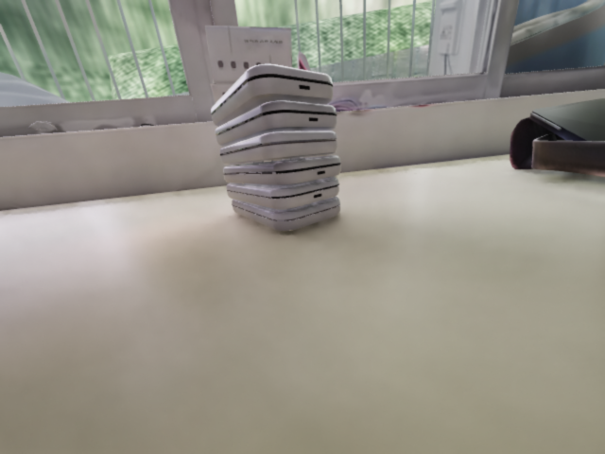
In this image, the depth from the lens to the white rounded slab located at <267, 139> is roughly 11.6 centimetres.
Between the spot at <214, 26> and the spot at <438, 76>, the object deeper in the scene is the spot at <438, 76>.
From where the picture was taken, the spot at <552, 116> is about 22.6 centimetres away.
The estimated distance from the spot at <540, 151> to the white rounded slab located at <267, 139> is 26.4 centimetres.
